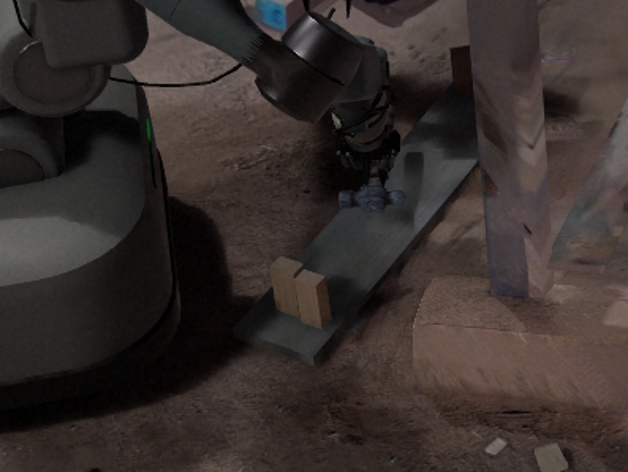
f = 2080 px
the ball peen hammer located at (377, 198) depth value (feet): 10
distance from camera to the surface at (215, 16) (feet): 8
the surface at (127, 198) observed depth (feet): 9
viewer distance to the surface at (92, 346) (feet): 9
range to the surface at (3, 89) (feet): 9
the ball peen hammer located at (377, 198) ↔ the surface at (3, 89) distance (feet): 2
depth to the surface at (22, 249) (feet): 9
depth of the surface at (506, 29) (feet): 8
